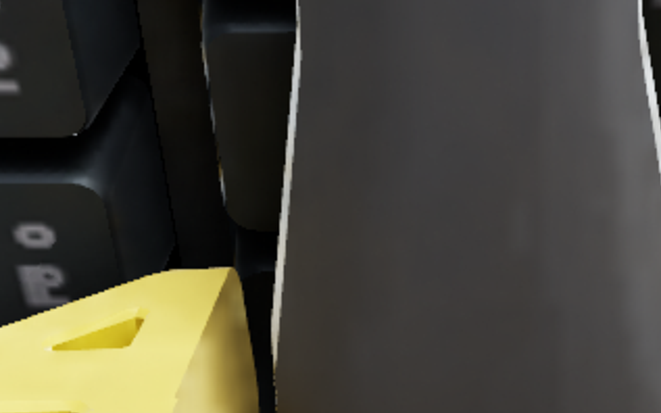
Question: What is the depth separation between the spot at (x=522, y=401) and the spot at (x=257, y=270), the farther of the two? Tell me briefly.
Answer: The spot at (x=257, y=270) is 2.1 cm farther back.

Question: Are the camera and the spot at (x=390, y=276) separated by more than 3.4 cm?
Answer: yes

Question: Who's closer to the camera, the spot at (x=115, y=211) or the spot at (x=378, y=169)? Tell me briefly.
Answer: The spot at (x=378, y=169) is in front.

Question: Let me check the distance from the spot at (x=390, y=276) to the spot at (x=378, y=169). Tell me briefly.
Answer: That's roughly 0.6 cm.

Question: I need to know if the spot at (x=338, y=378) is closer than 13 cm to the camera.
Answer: yes

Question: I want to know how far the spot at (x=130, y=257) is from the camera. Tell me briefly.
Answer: 9.8 cm, roughly.

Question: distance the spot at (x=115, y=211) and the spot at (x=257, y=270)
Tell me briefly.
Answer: About 1.0 cm apart.

